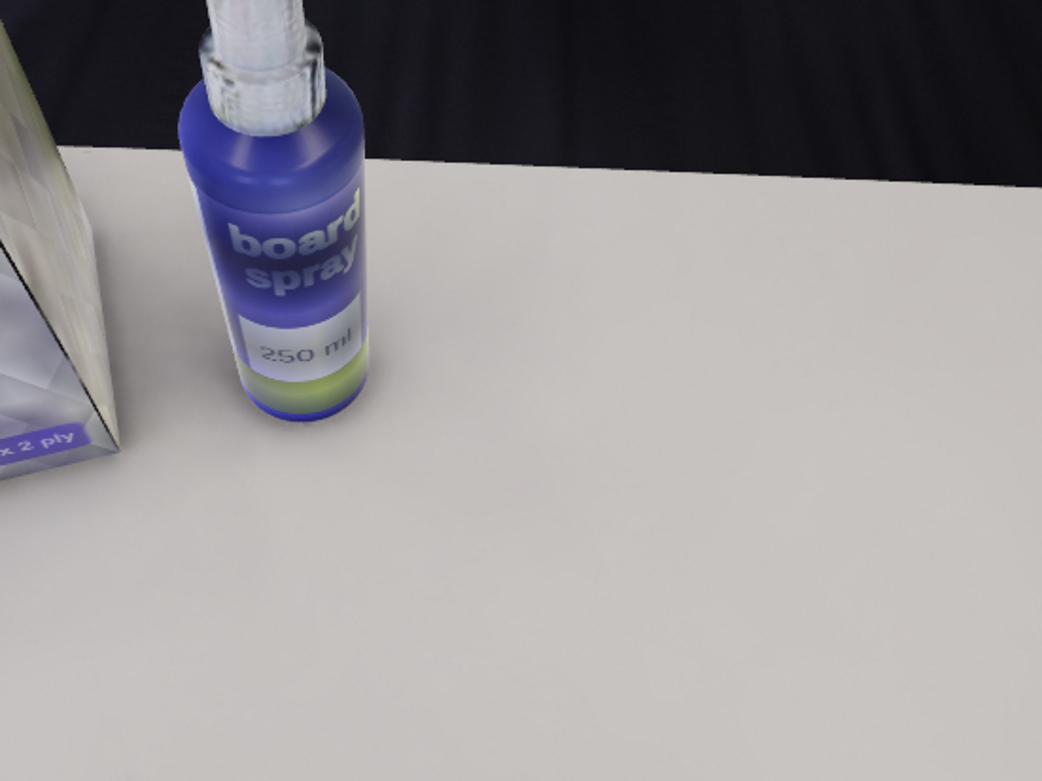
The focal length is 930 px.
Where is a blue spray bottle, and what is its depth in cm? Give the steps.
Location: (292, 207)
Edge pixels: (191, 183), (364, 140)
Size in the image = sqrt((364 - 191)^2 + (183 - 140)^2) = 178 px
Actual size ≈ 4.8 cm
Distance = focal length * actual size / size in the image = 930 * 4.8 / 178 = 25.1 cm
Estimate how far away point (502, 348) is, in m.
0.375
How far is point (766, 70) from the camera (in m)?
1.604
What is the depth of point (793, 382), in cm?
37.5
